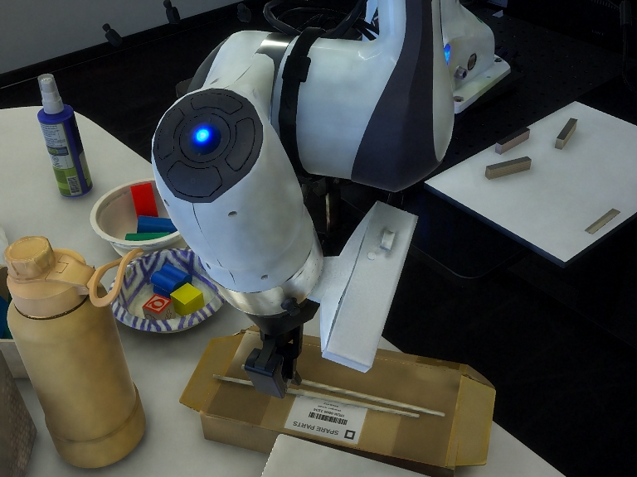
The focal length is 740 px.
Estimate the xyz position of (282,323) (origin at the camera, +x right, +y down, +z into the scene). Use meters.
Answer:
(-0.029, 0.069, 0.601)

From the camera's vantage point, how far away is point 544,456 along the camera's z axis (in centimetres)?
162.7

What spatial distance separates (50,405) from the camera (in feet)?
2.299

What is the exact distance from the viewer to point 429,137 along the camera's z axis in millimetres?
478

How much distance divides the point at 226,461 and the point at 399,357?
0.216 m

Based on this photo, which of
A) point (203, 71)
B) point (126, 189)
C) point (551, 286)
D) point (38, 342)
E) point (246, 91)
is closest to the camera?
point (246, 91)

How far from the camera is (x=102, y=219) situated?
1.018 metres

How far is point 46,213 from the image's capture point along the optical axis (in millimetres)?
1112

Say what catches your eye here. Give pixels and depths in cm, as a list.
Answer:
- blue spray bottle (75, 166): 110.8 cm
- red block (138, 191): 103.8 cm
- tan water bottle (88, 347): 66.3 cm
- white board (547, 167): 89.3 cm
- chopstick (367, 406): 75.1 cm

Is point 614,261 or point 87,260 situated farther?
point 614,261

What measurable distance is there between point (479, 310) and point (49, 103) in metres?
1.301

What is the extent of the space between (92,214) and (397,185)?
0.622 m

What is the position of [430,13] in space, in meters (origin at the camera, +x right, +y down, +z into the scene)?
(0.071, -0.142, 0.468)

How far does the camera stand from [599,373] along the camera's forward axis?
1.806 m

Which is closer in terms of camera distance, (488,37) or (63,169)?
(488,37)

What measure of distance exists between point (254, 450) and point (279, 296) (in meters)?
0.295

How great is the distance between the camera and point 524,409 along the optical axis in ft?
5.669

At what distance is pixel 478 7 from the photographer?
1.332 meters
